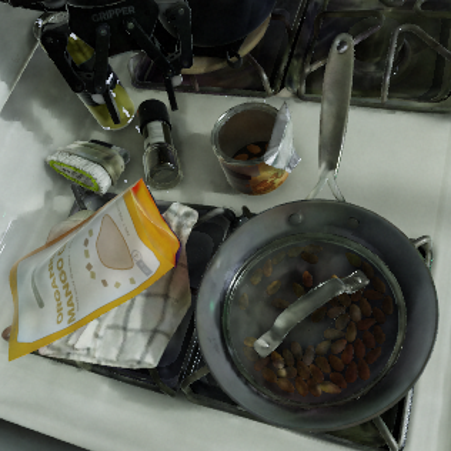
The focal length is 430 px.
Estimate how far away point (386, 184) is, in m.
0.486
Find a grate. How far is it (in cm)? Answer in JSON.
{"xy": [446, 14], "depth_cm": 50.3}
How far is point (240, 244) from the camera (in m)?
0.418
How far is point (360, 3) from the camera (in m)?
0.617
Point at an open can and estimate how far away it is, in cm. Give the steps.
Location: (234, 126)
Edges: (245, 102), (264, 193)
Size in the image = sqrt((264 - 245)**2 + (193 - 102)**2) = 93 px
Real size ~ 10.3 cm
Depth = focal length * real size / size in the image = 430 * 10.3 / 93 = 47.6 cm
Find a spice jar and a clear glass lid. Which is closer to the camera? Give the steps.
Spice jar: at (161, 171), depth ~ 51.0 cm
Clear glass lid: at (297, 347), depth ~ 37.4 cm
Comparison: 37.4 < 51.0
Closer: clear glass lid
